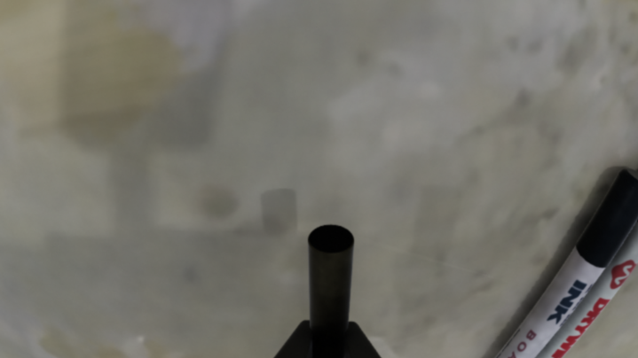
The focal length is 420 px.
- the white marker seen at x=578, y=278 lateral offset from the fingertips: Right: 8.8 cm.
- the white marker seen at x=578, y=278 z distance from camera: 12.7 cm.
